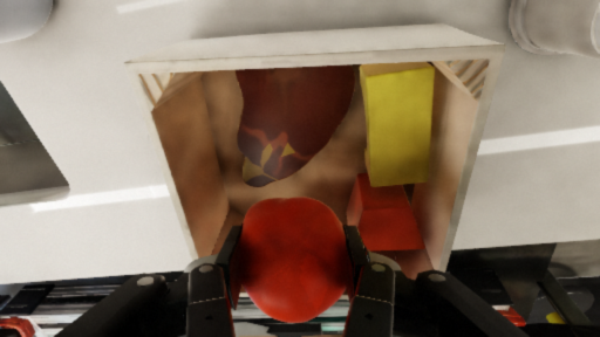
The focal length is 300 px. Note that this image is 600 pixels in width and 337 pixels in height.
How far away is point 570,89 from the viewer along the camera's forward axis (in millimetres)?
163

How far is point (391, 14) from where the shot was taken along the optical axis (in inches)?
5.95

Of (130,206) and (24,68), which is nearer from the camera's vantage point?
(24,68)

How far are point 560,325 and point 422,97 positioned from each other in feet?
0.85

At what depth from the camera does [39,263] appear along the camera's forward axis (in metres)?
0.27

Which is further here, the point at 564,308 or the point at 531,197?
the point at 564,308

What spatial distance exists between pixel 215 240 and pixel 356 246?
0.306 feet

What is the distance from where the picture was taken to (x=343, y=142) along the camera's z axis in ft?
0.60

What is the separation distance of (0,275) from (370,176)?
1.140 ft

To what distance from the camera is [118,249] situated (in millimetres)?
251

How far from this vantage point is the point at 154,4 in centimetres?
15.6

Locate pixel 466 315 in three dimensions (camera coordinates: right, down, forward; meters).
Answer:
(0.048, 0.042, 0.087)

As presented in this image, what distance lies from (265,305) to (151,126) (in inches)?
3.46

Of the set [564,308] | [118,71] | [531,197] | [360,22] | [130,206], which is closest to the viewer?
[360,22]

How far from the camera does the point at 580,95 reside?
0.16m

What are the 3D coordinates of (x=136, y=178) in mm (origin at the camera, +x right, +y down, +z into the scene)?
(-114, 7, 213)

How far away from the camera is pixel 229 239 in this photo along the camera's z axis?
136 mm
